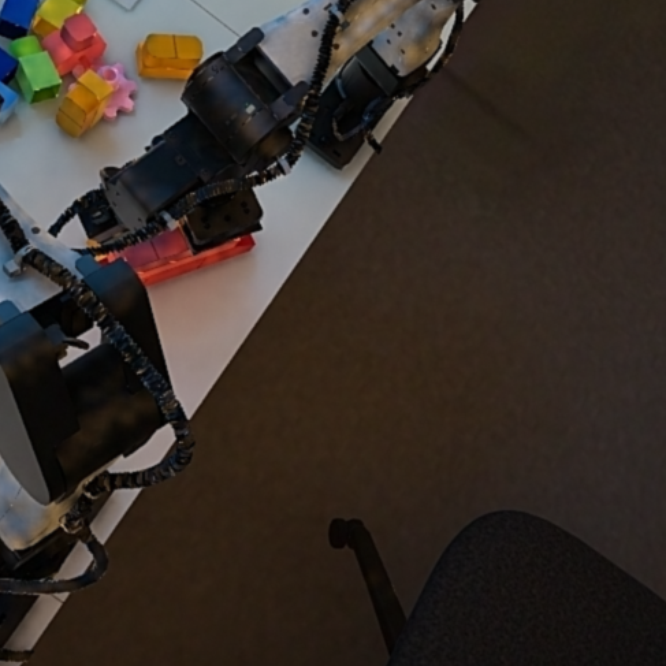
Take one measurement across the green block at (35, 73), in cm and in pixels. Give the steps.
Physical size ≈ 6.6 cm
Opposite edges: (19, 38), (48, 99)
Size in the image = sqrt((48 - 19)^2 + (99 - 38)^2) = 68 px
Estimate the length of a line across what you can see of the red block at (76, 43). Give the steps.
Physical size ≈ 5.5 cm
Opposite edges: (52, 60), (96, 30)
Size in the image = sqrt((96 - 52)^2 + (60 - 30)^2) = 53 px
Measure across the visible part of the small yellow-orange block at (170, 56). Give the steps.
Physical size ≈ 7.0 cm
Opposite edges: (135, 54), (200, 58)
Size in the image = sqrt((200 - 135)^2 + (58 - 54)^2) = 65 px
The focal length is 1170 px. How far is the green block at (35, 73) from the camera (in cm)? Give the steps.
Distance = focal length * physical size / size in the image = 1170 * 6.6 / 68 = 113.6 cm
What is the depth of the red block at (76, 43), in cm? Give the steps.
Distance = focal length * physical size / size in the image = 1170 * 5.5 / 53 = 121.4 cm
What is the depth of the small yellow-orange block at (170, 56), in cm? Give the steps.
Distance = focal length * physical size / size in the image = 1170 * 7.0 / 65 = 126.0 cm
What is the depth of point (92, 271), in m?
0.638
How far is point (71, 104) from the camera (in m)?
1.126
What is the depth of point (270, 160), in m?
0.860
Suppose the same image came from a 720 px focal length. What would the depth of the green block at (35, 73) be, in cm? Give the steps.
Distance = focal length * physical size / size in the image = 720 * 6.6 / 68 = 69.9 cm
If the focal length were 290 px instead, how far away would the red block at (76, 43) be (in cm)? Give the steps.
Distance = focal length * physical size / size in the image = 290 * 5.5 / 53 = 30.1 cm
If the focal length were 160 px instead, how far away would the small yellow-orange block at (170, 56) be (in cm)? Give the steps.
Distance = focal length * physical size / size in the image = 160 * 7.0 / 65 = 17.2 cm
